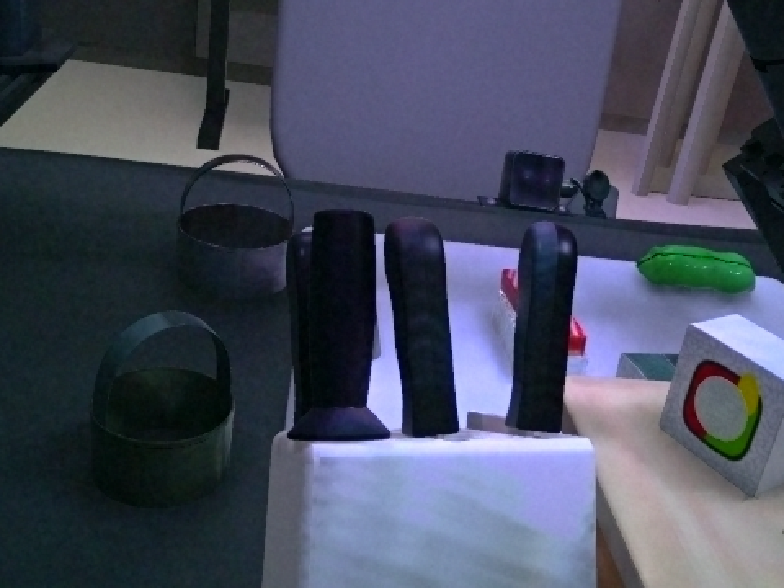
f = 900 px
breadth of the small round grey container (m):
0.069
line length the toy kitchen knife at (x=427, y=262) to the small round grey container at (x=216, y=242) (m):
0.395
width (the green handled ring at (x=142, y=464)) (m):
0.057
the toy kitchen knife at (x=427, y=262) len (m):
0.053
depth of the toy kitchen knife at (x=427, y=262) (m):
0.217
